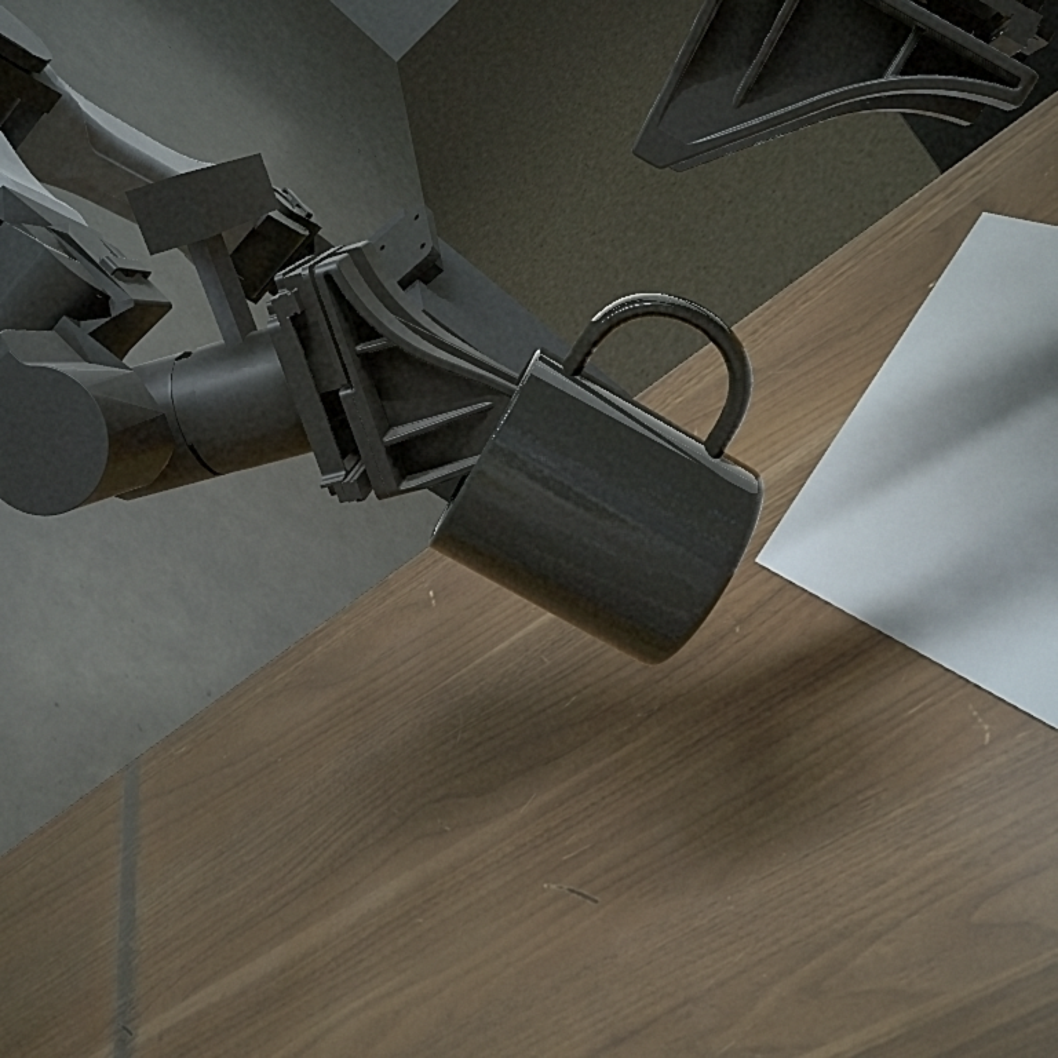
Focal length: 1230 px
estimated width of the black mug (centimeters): 10
